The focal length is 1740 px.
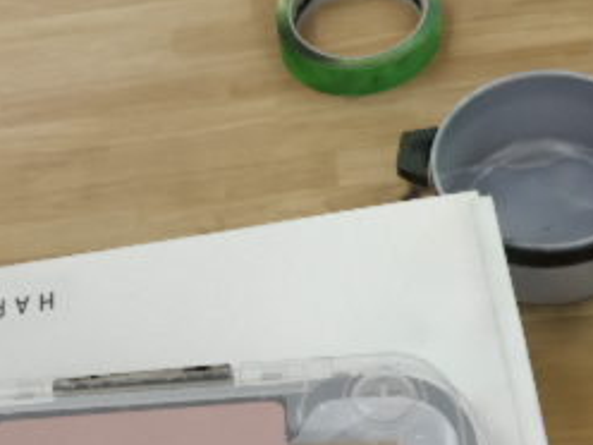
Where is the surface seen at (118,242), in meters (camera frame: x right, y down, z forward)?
(-0.105, 0.012, 1.020)

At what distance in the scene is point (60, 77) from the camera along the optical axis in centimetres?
110.6

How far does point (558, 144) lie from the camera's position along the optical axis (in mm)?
1015

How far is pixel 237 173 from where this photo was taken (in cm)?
104.1

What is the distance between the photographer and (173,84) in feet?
3.578

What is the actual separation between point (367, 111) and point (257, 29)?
4.02 inches

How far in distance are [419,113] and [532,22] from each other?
9.7 centimetres

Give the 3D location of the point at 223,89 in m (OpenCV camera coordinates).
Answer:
(-0.045, -0.083, 1.083)

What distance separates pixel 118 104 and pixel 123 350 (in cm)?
28.4

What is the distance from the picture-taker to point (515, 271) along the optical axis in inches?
36.62

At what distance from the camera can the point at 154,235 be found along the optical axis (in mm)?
1020

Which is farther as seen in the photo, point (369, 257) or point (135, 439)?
point (369, 257)

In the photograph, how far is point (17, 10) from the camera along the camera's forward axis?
1.148 m

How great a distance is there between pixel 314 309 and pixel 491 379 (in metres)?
0.093

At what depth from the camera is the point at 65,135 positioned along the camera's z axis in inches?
42.37

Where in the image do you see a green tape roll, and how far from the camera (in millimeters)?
(335, 72), 1054 millimeters
